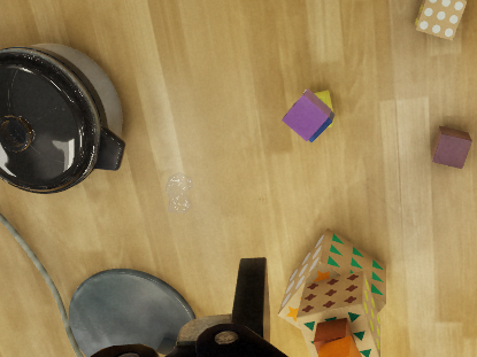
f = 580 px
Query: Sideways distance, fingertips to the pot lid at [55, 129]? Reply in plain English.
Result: 23 cm to the left, more or less.
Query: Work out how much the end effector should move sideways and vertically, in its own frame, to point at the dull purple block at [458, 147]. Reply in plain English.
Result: To center the dull purple block at [458, 147] on the tool axis, the gripper moves 10 cm to the right and 5 cm down.
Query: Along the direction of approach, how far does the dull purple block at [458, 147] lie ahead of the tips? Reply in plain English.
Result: About 31 cm, forward only.
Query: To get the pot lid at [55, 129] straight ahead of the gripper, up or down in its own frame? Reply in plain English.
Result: In the tool frame, pointing straight at the pot lid at [55, 129] requires the gripper to move down.
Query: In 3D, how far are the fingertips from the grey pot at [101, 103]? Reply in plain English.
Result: It's 39 cm.
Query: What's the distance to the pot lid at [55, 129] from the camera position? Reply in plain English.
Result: Maybe 47 cm.
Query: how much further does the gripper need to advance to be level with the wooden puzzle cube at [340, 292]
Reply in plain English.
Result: It's 26 cm.
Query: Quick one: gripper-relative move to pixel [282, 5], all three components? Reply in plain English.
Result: It's 4 cm to the left, 6 cm up and 35 cm forward.
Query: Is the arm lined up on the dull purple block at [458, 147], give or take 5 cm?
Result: no
